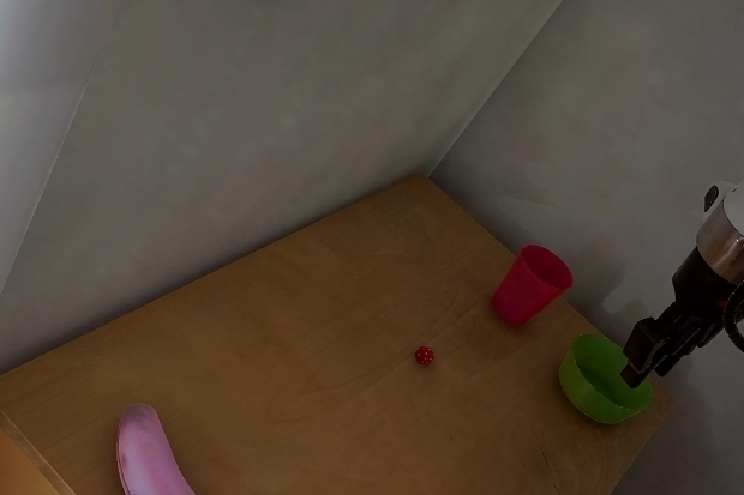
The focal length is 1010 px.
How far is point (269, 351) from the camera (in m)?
1.065
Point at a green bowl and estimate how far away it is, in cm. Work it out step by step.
Position in the image: (613, 398)
Endpoints: (570, 346), (633, 415)
Size in pixels = √((633 − 570)² + (415 − 346)²) = 93 px
Real size ≈ 11.0 cm
Distance = focal length × real size ÷ size in pixels = 1010 × 11.0 ÷ 93 = 119.5 cm
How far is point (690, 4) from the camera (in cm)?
121.5
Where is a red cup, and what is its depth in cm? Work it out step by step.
Position in the image: (521, 293)
Endpoints: (499, 315), (557, 256)
Size in pixels = √((557 − 499)² + (315 − 256)²) = 83 px
Real size ≈ 10.7 cm
Distance = focal length × real size ÷ size in pixels = 1010 × 10.7 ÷ 83 = 130.2 cm
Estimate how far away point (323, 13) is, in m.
0.813
